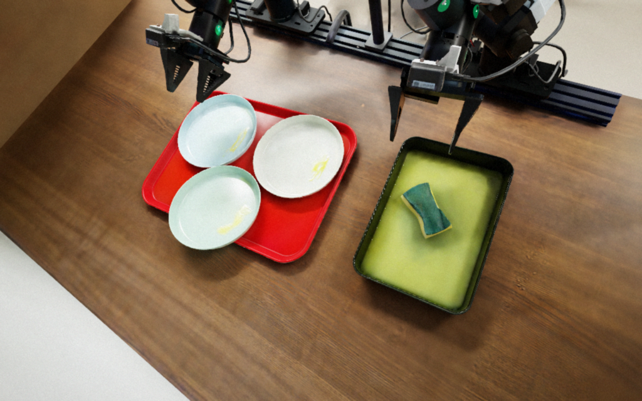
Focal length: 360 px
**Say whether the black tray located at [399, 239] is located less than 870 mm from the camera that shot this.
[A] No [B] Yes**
B

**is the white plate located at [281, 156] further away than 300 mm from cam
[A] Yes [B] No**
A

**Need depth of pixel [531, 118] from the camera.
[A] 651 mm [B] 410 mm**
A

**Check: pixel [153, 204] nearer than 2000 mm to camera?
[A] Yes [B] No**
A

